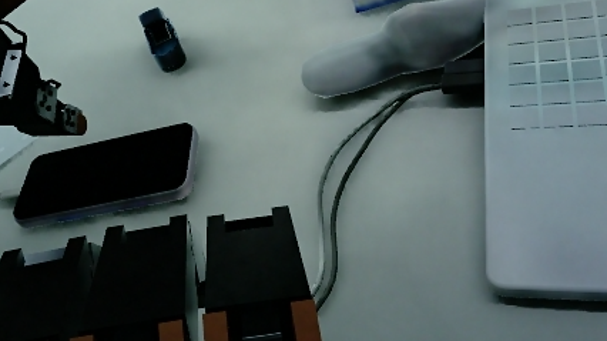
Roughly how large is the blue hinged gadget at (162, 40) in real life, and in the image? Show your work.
Real span ≈ 6.1 cm
Edge pixels: (150, 10), (175, 69)
Span in the image = √((175 − 150)² + (69 − 10)²) = 64 px
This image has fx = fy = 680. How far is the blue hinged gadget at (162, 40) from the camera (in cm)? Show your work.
Distance from the camera = focal length × real span / span in the image = 680 × 6.1 / 64 = 64.8 cm
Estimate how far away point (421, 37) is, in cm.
49.0
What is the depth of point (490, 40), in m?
0.479
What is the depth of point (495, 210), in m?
0.396
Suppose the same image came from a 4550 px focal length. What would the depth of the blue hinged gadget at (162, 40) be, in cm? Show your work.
Distance from the camera = focal length × real span / span in the image = 4550 × 6.1 / 64 = 433.7 cm
